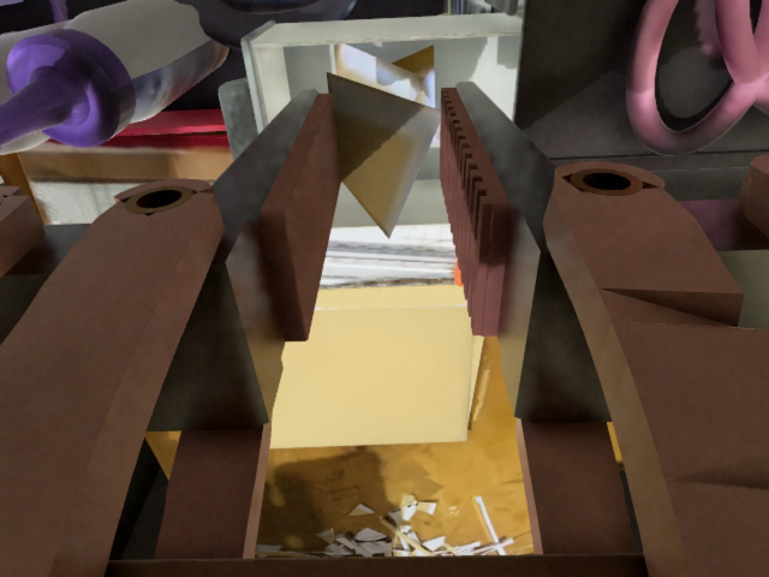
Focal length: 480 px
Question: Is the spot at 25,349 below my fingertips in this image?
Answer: Yes.

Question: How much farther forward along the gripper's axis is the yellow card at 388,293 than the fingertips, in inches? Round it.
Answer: Roughly 6 inches.

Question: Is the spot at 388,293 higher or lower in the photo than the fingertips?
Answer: Lower.

